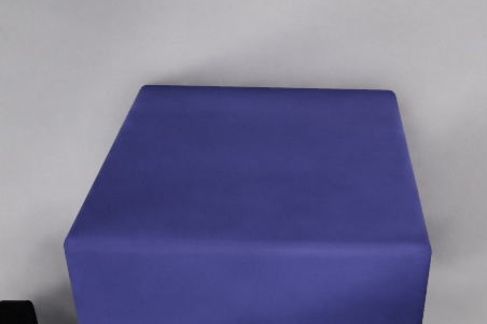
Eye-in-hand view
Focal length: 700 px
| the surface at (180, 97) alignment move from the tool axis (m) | left: 0.021, then up: 0.029 |
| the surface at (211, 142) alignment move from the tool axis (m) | left: 0.012, then up: 0.028 |
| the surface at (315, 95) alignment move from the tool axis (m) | right: 0.009, then up: 0.029 |
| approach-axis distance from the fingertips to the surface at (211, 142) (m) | 0.011 |
